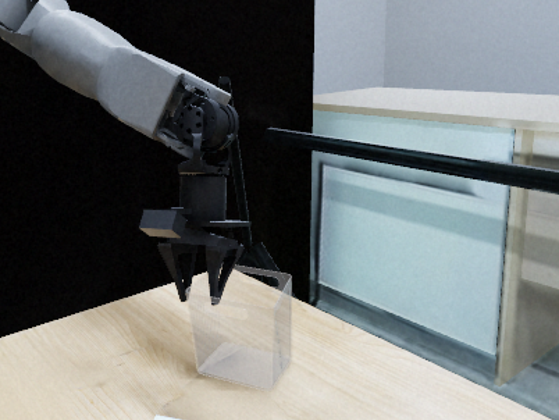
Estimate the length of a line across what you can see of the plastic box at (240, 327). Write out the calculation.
True size ≈ 12.2 cm
Opposite edges: (190, 327), (292, 327)
Size in pixels = 292 − 190 = 102 px
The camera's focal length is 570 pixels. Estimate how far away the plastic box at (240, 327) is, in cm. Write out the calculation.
Distance from the camera = focal length × true size ÷ size in pixels = 570 × 12.2 ÷ 102 = 68.2 cm
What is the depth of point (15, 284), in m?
1.918
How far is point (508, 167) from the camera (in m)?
1.273
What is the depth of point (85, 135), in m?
2.002
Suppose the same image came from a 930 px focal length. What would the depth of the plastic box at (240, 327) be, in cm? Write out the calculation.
Distance from the camera = focal length × true size ÷ size in pixels = 930 × 12.2 ÷ 102 = 111.2 cm
